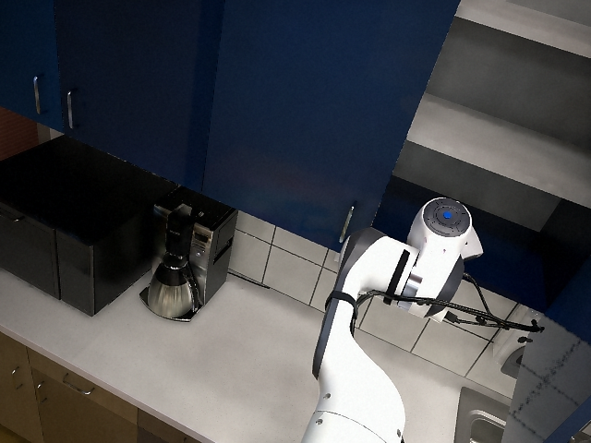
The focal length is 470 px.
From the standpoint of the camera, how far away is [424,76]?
2.818ft

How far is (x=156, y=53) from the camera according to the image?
1.050 m

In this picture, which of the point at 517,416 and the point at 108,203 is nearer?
the point at 517,416

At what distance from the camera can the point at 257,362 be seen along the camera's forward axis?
151.2cm

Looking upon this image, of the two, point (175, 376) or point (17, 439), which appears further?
point (17, 439)

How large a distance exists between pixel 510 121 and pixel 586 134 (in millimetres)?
174

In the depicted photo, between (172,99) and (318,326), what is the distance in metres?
0.973

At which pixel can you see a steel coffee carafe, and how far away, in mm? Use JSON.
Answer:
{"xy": [176, 287], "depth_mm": 1505}

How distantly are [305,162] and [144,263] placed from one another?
34.08 inches

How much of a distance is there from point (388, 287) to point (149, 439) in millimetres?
1162

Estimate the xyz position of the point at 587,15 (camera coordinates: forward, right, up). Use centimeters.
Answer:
(100.9, 63.3, 44.7)

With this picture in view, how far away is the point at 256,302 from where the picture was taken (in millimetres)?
1721

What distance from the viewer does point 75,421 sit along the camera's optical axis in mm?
1626

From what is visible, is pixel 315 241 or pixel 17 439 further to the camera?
pixel 17 439

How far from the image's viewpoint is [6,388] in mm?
1708

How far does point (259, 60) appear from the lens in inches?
37.95

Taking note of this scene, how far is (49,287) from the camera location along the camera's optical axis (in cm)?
148.6

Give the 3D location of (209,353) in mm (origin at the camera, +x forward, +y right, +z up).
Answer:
(1497, -277, -426)
